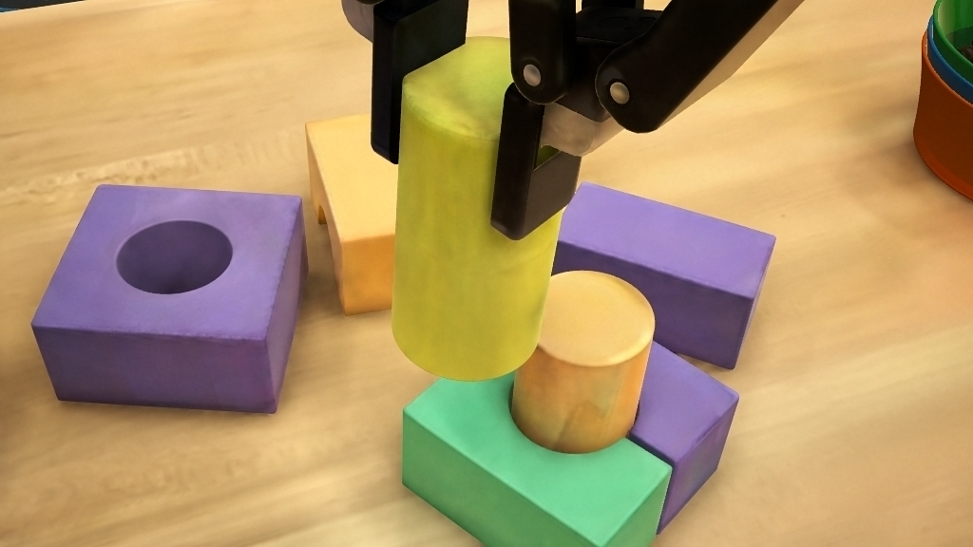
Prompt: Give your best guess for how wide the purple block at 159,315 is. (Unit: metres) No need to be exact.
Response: 0.09

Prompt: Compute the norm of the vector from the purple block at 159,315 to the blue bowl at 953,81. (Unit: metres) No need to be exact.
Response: 0.33

